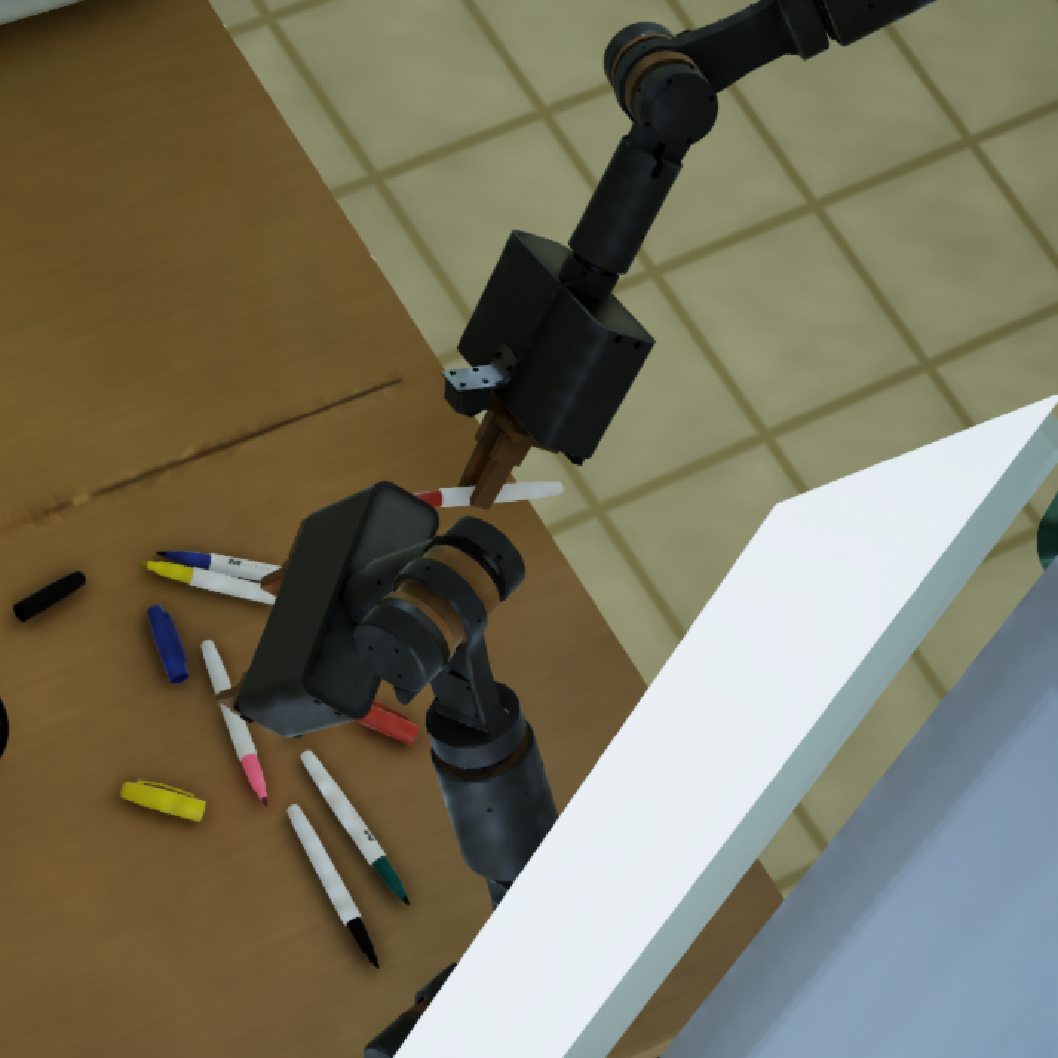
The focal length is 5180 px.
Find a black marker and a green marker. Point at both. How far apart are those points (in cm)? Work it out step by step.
Black marker: at (349, 916), depth ≈ 329.2 cm
Green marker: at (333, 790), depth ≈ 333.6 cm
Difference in the image plane ≈ 7.9 cm
Depth difference = 333.6 − 329.2 = 4.4 cm
Distance = √(difference in the image plane² + depth difference²) = √(7.9² + 4.4²) = 9.0 cm
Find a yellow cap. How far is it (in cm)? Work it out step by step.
Location: (175, 807)
Opposite edges: (123, 786), (204, 810)
Size in the image = √((204 − 123)² + (810 − 786)²) = 84 px
Physical size ≈ 5.4 cm
Depth = focal length × physical size ÷ size in the image = 5180 × 5.4 ÷ 84 = 333.0 cm
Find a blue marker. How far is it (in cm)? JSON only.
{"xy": [178, 557], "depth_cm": 339.6}
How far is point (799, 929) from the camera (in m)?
2.31
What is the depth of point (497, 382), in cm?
328.6
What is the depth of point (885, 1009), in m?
2.23
